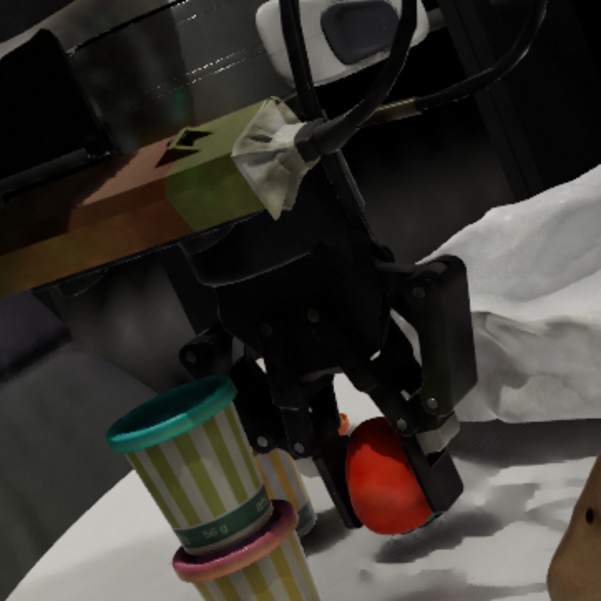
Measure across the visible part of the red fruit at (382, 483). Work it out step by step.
True size ≈ 5.0 cm
Edge pixels: (353, 428), (409, 532)
Apparent size = sqrt((409 - 353)^2 + (532 - 428)^2) = 118 px
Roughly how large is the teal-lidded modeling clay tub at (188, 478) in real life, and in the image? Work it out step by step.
True size ≈ 4.8 cm
Edge pixels: (181, 433), (235, 544)
Apparent size = sqrt((235 - 181)^2 + (544 - 433)^2) = 123 px
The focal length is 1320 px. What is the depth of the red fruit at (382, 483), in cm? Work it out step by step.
Distance from the camera = focal length * true size / apparent size = 1320 * 5.0 / 118 = 55.9 cm
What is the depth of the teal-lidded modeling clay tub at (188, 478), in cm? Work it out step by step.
Distance from the camera = focal length * true size / apparent size = 1320 * 4.8 / 123 = 51.5 cm
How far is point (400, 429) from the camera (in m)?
0.54
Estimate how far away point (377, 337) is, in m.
0.54
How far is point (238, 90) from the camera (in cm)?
48.4
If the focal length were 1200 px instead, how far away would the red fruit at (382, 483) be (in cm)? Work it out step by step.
Distance from the camera = focal length * true size / apparent size = 1200 * 5.0 / 118 = 50.8 cm
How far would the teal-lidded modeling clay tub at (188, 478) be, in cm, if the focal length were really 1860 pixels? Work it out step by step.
Distance from the camera = focal length * true size / apparent size = 1860 * 4.8 / 123 = 72.6 cm
